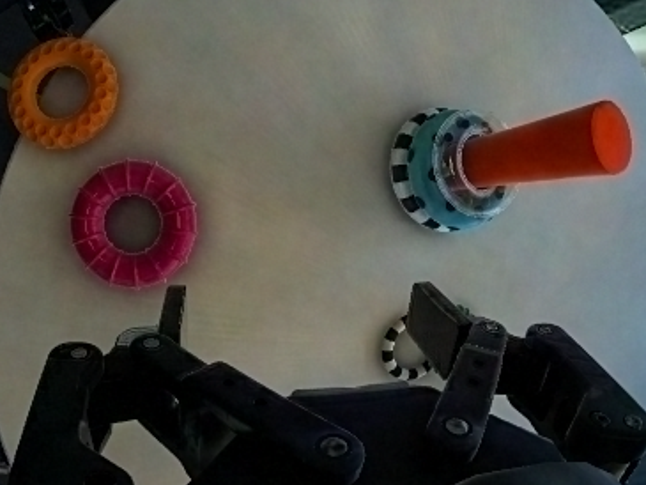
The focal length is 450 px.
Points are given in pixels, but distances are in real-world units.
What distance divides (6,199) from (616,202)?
64.1 centimetres

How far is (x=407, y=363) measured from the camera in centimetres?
39.1

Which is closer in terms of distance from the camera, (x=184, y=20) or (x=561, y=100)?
(x=184, y=20)

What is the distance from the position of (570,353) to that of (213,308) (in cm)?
27.0

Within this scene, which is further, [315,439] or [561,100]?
[561,100]

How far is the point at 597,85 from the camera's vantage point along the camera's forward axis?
1.521 feet

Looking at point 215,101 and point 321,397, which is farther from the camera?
point 215,101

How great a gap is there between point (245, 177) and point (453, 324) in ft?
0.770

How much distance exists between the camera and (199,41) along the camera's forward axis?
12.65 inches

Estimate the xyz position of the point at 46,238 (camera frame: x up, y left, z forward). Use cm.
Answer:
(0.1, 20.7, 29.3)

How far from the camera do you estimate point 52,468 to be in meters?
0.062

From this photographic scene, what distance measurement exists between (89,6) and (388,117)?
57.7 centimetres

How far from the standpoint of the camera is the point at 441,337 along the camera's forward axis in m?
0.150

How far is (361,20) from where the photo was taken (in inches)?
14.31

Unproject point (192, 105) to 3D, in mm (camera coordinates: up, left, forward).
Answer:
(106, 99, 323)

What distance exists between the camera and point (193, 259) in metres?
0.329

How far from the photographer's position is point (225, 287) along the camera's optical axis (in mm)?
338
